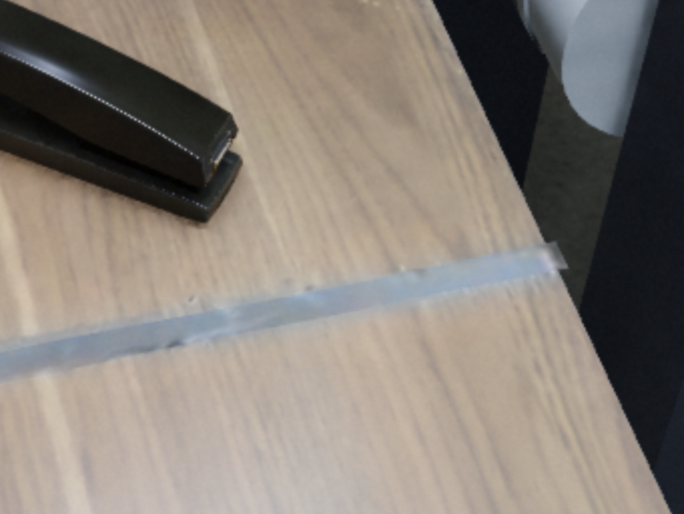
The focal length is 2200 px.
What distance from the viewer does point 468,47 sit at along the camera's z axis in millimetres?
1878

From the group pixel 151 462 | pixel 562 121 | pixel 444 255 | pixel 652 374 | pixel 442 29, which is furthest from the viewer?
pixel 562 121

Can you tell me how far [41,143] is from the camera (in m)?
0.931

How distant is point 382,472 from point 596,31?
0.610 m

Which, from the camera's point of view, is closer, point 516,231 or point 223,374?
point 223,374

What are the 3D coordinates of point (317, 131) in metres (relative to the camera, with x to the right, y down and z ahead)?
(-0.011, -0.055, 0.965)

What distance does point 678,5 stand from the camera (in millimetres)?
1315

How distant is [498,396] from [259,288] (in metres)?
0.109

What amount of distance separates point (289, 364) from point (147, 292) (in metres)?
0.067

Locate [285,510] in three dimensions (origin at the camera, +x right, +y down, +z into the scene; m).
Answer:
(-0.021, 0.096, 0.838)

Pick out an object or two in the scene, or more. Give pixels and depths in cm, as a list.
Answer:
- black stapler [131, 127]: 90.1 cm

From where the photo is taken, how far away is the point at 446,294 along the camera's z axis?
91.2 cm

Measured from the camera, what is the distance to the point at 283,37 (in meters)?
1.001

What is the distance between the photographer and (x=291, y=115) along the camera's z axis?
97.0 cm

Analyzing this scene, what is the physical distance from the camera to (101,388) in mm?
868

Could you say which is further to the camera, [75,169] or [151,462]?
[75,169]

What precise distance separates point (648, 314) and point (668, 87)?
173mm

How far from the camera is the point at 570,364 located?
0.894 m
